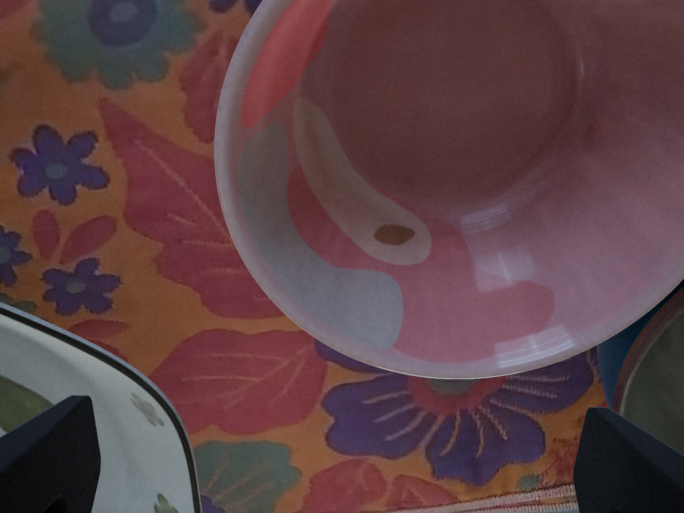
By how much should the gripper move forward to bring its tips level with the spot at pixel [21, 165]?
(1) 167 mm
(2) 76 mm
-> 1
Determine whether the spot at pixel [49, 116] is within 500 mm of the end-effector fingertips.
(1) Yes
(2) No
-> 1
After a 100 mm push forward along its pointing axis, is the end effector still shy of the spot at pixel [203, 461]?
(1) No
(2) Yes
-> 2
What's the horizontal offset of the spot at pixel [203, 461] from the tool tip in this view?
(1) 62 mm left
(2) 62 mm right
-> 1
How far should you strafe to line up with the spot at pixel [21, 165]?
(1) 113 mm right
(2) 113 mm left
-> 2
Along the hand's up/down axis, how far is the spot at pixel [203, 461] from the gripper's pointing line?
(1) 166 mm down
(2) 166 mm up
-> 1
